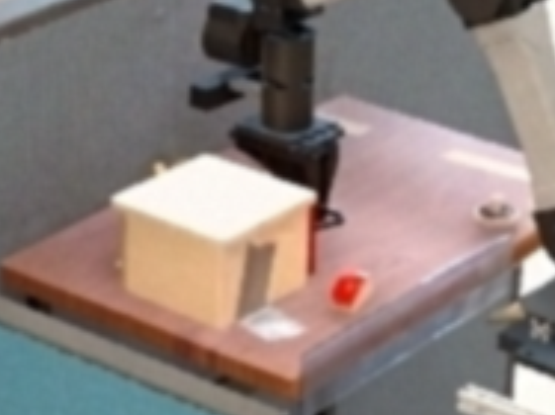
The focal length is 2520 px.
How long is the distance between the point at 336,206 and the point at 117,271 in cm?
28.6

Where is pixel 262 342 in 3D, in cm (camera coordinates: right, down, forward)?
(-1.5, 13.3, 249.0)

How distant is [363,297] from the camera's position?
8.404 ft

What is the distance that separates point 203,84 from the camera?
8.797 ft

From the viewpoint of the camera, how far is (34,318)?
2.38 m

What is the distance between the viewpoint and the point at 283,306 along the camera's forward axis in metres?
2.56

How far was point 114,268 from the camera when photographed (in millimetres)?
2630

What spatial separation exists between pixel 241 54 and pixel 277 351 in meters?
0.35

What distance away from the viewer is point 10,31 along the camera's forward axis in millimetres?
2552

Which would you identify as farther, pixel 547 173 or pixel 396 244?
pixel 396 244

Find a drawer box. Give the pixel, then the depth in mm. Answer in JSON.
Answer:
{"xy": [191, 277], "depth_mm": 2514}

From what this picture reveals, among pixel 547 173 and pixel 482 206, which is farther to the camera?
pixel 482 206

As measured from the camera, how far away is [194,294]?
2.52 meters

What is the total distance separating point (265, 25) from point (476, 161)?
1.345 ft

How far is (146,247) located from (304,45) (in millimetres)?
270

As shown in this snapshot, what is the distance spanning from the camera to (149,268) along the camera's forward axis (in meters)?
2.55

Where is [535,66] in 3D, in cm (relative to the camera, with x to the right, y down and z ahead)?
(25.0, -13.6, 243.7)
